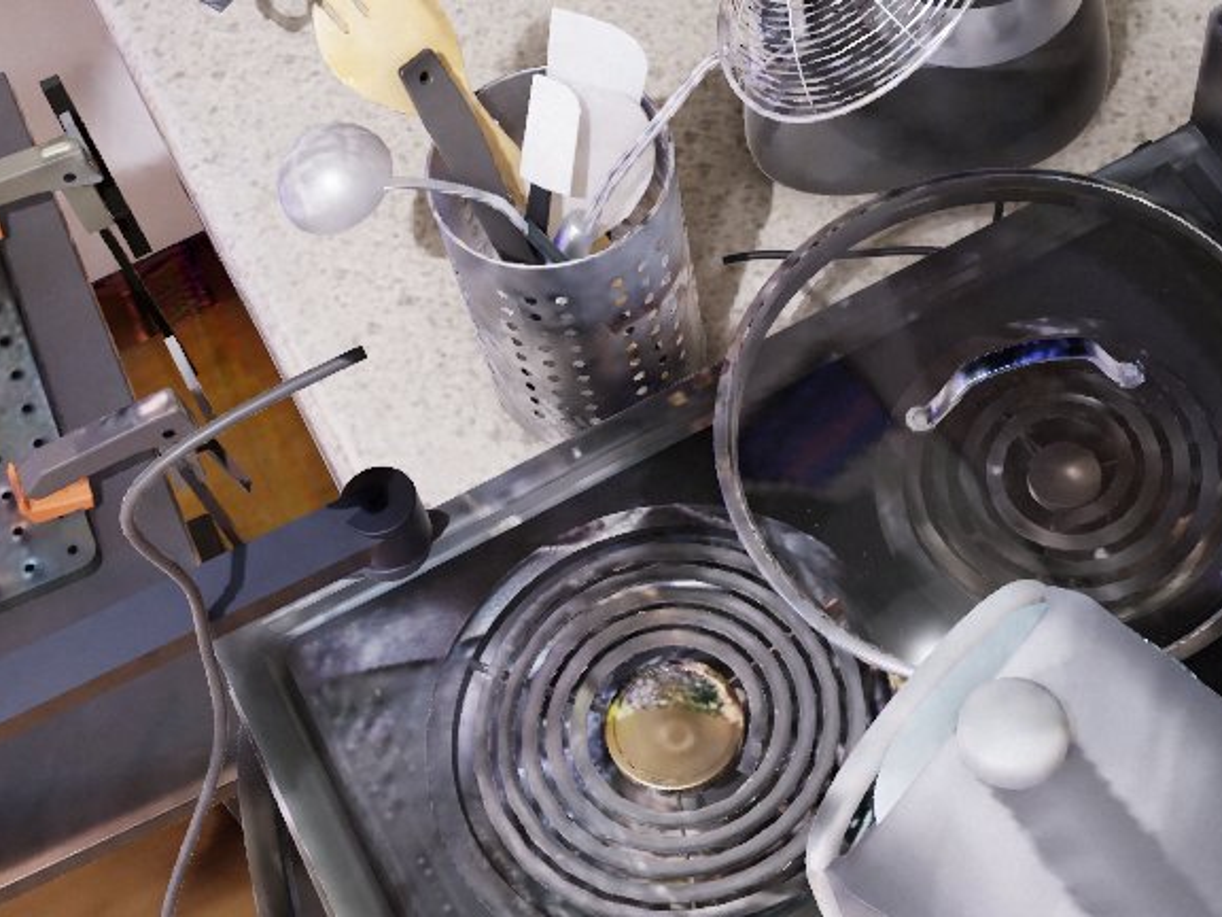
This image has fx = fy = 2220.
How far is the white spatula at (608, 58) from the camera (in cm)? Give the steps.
True size ≈ 4.7 cm
Opposite edges: (549, 44), (646, 67)
Size in pixels = √((646 − 549)² + (67 − 44)²) = 100 px
Distance from the camera = focal length × true size ÷ size in pixels = 2220 × 4.7 ÷ 100 = 104.3 cm
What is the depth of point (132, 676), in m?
0.724
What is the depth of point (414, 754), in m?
1.058
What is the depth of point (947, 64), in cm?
115.8
